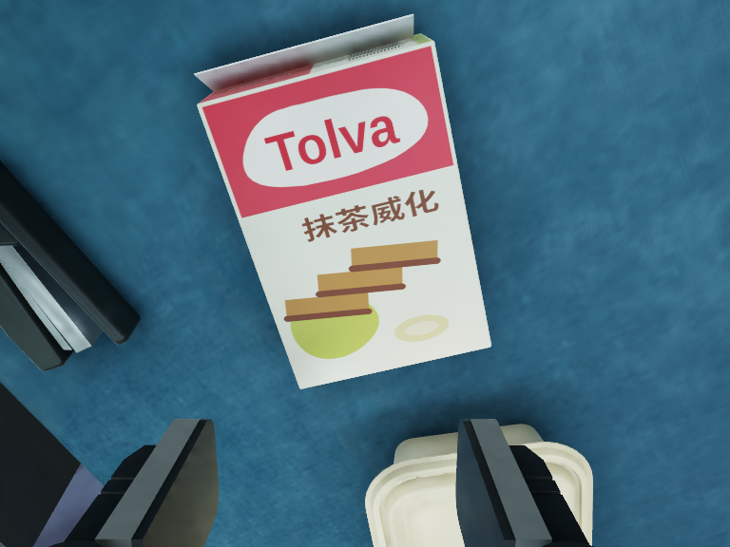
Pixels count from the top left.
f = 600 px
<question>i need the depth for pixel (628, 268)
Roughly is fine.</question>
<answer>Somewhere near 33 cm.</answer>
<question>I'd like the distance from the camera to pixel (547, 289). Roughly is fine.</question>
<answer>About 34 cm.</answer>
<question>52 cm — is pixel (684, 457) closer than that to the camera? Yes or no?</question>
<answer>Yes.</answer>
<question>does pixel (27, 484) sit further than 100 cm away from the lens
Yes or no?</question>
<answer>No.</answer>
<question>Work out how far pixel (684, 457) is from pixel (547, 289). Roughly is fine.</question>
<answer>roughly 16 cm</answer>
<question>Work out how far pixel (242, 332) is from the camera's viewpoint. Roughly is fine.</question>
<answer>Roughly 35 cm.</answer>
